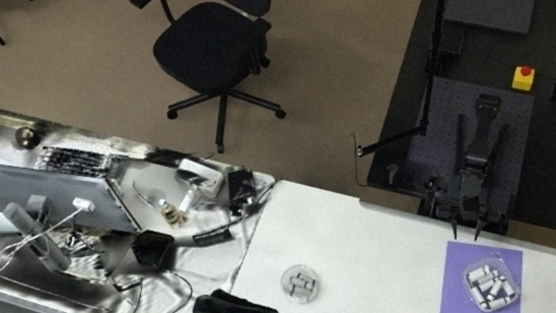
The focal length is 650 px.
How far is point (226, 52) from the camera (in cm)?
282.9
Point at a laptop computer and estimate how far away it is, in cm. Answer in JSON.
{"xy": [511, 13], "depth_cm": 272.2}
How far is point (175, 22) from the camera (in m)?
3.228
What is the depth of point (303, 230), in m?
2.363
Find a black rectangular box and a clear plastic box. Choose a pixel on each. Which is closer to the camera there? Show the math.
Black rectangular box: pixel (245, 190), depth ≈ 241.2 cm
Clear plastic box: pixel (484, 285), depth ≈ 214.3 cm
Depths: 214.3 < 241.2
Closer: clear plastic box
